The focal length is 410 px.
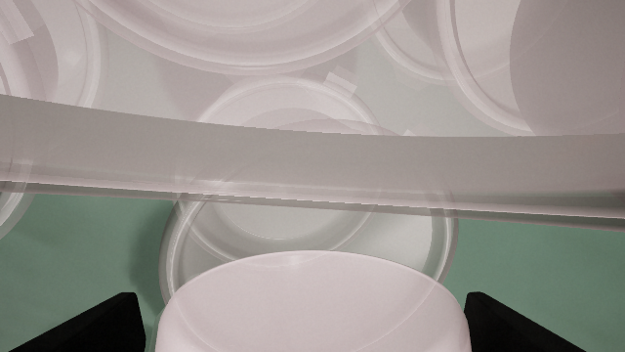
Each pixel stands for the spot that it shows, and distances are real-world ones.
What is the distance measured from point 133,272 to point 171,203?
40 mm

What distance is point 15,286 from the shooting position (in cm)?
17.9

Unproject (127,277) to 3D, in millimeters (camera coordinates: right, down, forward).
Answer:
(-85, 46, 189)

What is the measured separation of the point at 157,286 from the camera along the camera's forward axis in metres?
0.195

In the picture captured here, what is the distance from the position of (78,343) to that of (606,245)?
0.945ft

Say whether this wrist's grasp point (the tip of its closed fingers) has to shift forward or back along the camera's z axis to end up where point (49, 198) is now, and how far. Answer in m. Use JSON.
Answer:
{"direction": "forward", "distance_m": 0.078}

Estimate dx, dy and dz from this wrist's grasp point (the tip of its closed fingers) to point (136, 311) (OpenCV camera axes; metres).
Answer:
(-0.034, -0.002, -0.003)

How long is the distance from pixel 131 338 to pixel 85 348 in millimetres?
17

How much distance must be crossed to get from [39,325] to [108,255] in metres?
0.051

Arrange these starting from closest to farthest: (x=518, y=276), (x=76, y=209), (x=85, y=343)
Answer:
(x=85, y=343)
(x=76, y=209)
(x=518, y=276)

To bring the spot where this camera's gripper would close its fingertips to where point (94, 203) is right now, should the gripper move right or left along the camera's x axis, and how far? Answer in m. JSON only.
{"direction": "left", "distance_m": 0.088}

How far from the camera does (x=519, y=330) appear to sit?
0.064 metres

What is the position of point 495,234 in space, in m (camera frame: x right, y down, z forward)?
(0.101, 0.032, 0.227)

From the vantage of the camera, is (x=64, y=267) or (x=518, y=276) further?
(x=518, y=276)

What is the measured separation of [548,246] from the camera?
241 millimetres

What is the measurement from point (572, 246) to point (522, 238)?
39 millimetres

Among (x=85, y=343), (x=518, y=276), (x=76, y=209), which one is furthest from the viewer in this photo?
(x=518, y=276)

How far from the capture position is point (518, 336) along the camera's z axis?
6.3 cm

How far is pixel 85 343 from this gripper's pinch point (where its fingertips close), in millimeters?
40

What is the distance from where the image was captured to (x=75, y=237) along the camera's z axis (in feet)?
0.573

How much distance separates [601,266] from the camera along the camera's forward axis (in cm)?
26.1

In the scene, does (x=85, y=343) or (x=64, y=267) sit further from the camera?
(x=64, y=267)

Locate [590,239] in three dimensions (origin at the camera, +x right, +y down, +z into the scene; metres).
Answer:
(0.166, 0.038, 0.246)

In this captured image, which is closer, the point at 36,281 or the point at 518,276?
the point at 36,281

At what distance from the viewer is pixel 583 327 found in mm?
288

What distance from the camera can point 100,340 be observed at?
0.227ft

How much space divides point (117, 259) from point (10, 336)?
0.065 meters
